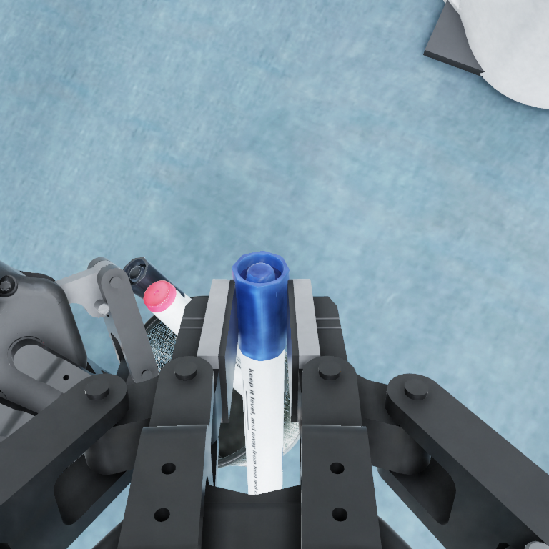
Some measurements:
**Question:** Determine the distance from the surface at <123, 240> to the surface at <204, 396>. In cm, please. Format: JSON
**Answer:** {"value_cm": 36.5}

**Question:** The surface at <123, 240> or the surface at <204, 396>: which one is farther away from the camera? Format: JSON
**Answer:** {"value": "surface at <123, 240>"}

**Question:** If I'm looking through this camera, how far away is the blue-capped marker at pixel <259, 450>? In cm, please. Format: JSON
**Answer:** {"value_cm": 20.5}

